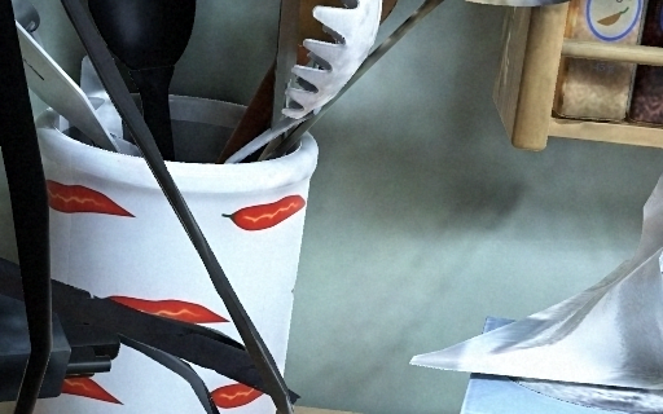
Euclidean the wooden spice rack near (522, 32)–the pasta server near (336, 71):
12.5 cm
distance camera to the pasta server near (336, 71):
71.0 cm
the wooden spice rack near (522, 32) observed depth:
79.1 cm
closest to lens, the point at (257, 299) or the point at (312, 403):
the point at (257, 299)
closer: the point at (661, 405) or the point at (523, 108):
the point at (661, 405)
which farther the point at (446, 154) vs the point at (473, 347):
the point at (446, 154)
